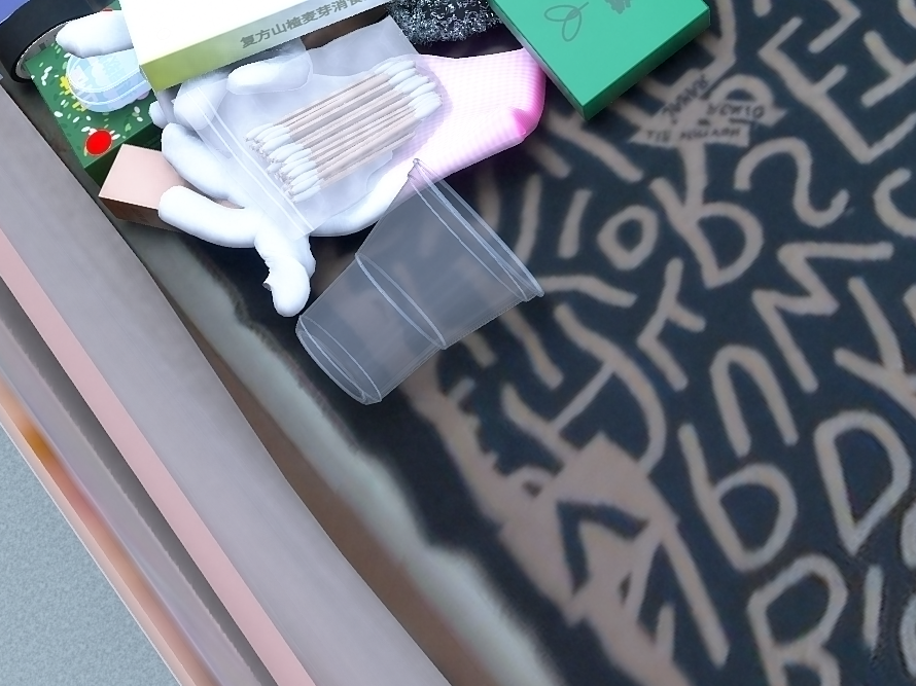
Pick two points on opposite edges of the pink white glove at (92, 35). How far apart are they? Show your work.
Physical size ≈ 1.6 cm
Edge pixels: (88, 15), (97, 55)
Size in pixels = √((97 − 88)² + (55 − 15)²) = 41 px
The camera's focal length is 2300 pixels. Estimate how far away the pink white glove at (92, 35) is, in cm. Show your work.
Depth = focal length × physical size / size in pixels = 2300 × 1.6 / 41 = 89.8 cm
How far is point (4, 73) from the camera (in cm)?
95.2
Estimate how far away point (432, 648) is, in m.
0.779
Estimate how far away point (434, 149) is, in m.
0.834
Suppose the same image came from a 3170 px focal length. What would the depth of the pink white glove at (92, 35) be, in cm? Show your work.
Depth = focal length × physical size / size in pixels = 3170 × 1.6 / 41 = 123.7 cm
